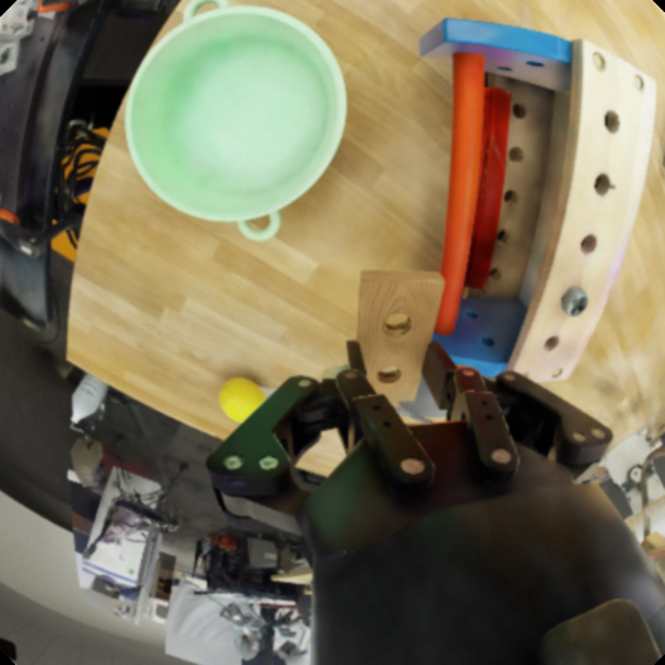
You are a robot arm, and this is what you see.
1. What's the additional depth of pixel column 514, row 303 compared with the light green pot @ column 251, row 80?
Around 10.5cm.
2. Pixel column 551, row 340 to the grey toy bolt @ column 578, row 300, how far?
Around 5.1cm.
3. the depth at the small wooden block @ column 373, row 302?
Around 14.8cm.
4. Pick the farther one: pixel column 568, row 419 or the grey toy bolt @ column 578, row 300.
The grey toy bolt @ column 578, row 300.
5. What's the as-the-crow-flies distance from pixel column 89, row 346 to the small wooden block @ column 373, row 302?
Around 41.7cm.
